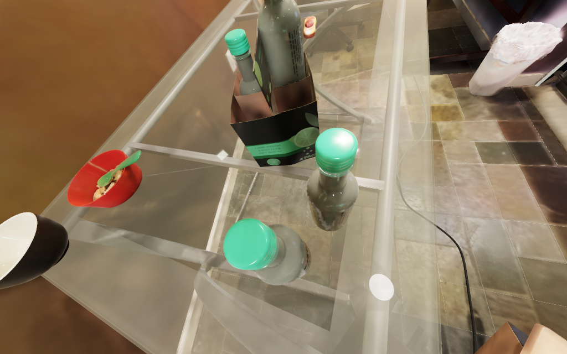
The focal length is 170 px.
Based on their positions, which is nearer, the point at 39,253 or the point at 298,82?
the point at 298,82

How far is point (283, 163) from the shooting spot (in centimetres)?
29.4

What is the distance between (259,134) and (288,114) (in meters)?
0.05

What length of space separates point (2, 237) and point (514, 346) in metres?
0.77

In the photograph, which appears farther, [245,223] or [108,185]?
[108,185]

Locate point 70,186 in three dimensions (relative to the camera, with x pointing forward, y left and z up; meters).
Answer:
(0.324, 0.400, -0.017)

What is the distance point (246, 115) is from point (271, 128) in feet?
0.24

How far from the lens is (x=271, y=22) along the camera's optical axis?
177 millimetres

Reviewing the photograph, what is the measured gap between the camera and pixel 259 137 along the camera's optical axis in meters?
0.24

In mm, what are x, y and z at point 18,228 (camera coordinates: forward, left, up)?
(301, 462, -89)

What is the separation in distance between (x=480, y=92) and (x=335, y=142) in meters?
1.69

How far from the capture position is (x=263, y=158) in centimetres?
28.2

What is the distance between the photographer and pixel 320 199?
0.489ft

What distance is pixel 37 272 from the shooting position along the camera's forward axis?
0.888ft

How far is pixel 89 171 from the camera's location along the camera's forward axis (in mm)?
350

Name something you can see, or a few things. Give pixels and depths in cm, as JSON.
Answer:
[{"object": "bin", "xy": [492, 78], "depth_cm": 102.9}, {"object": "red bowl", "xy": [118, 194], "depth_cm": 31.4}]

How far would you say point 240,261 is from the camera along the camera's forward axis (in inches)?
3.29

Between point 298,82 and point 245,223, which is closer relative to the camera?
point 245,223
